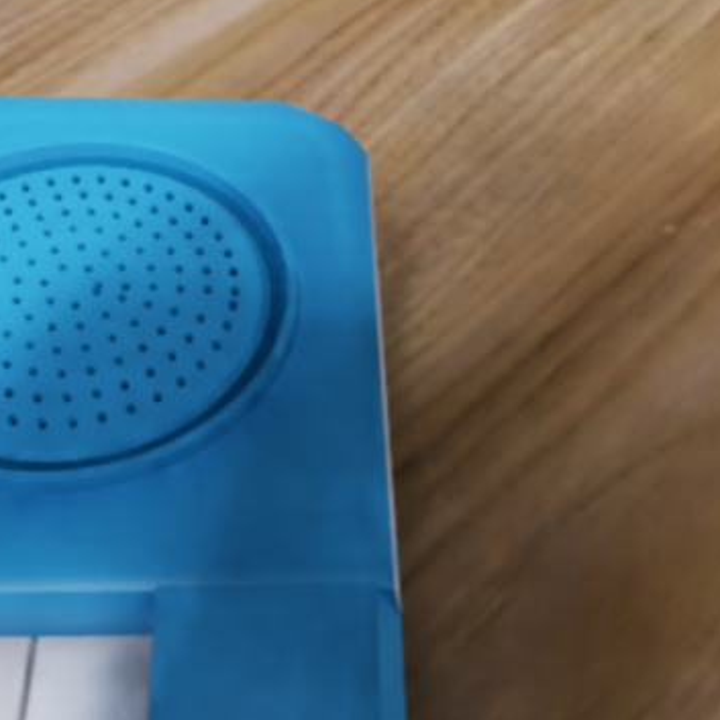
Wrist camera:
I'd like the distance from the camera to point (543, 278).
Approx. 212 mm
Depth of point (215, 227) minus depth of point (72, 612)?
Approx. 35 mm
How far is point (610, 139) from where the picture was taken?
Approx. 243 mm
From the camera, how far is point (641, 158)?
Approx. 239 mm
how far point (543, 278) from point (610, 139)
Approx. 52 mm
Verify: point (382, 555) has smaller depth from the camera than point (431, 255). (Y/N)
Y
Measure the straight-line distance from point (215, 227) to point (72, 612).
Approx. 65 mm
